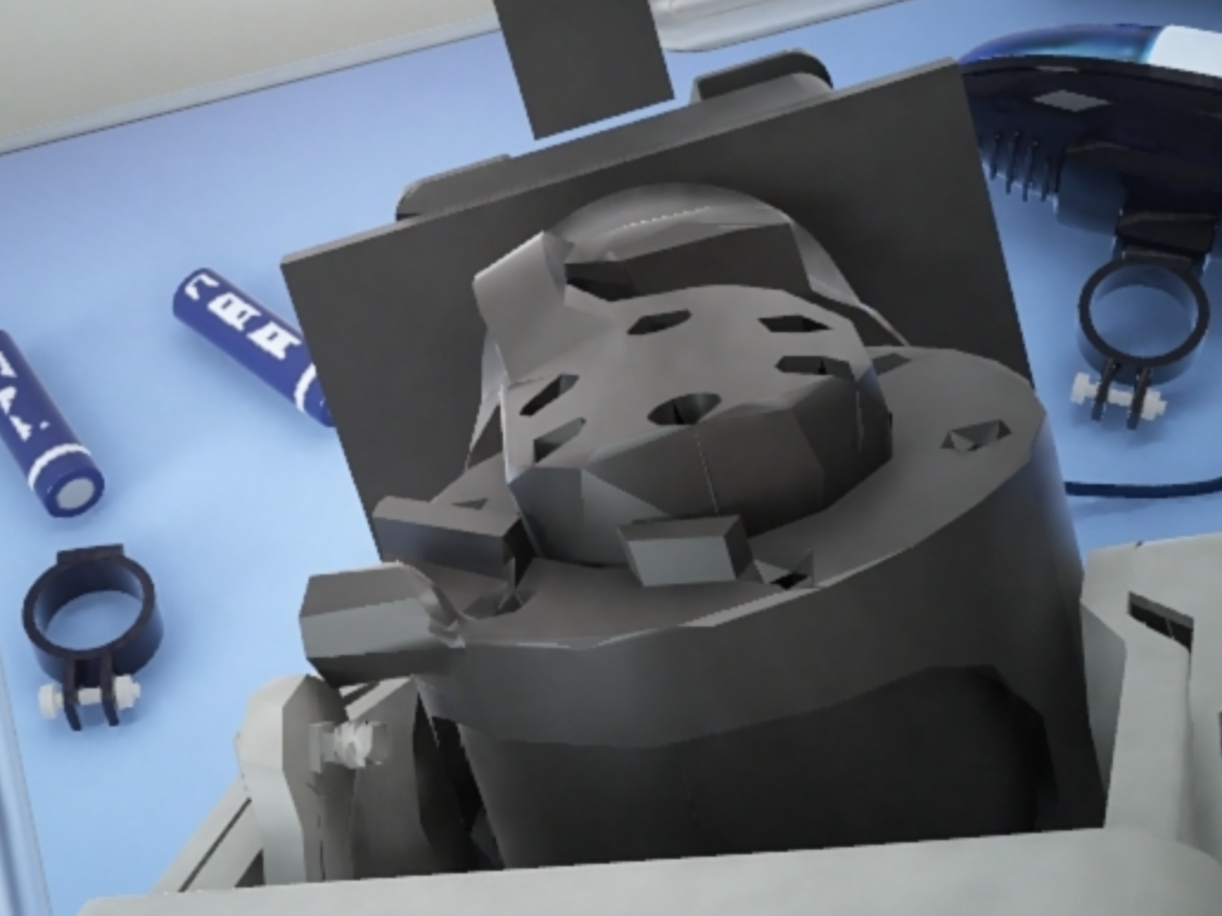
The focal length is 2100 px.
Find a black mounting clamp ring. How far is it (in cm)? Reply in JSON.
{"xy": [1135, 271], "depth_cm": 44.3}
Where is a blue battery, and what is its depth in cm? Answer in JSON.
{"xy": [48, 440], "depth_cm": 43.5}
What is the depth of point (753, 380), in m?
0.178
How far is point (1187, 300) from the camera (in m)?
0.441
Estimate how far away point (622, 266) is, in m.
0.234
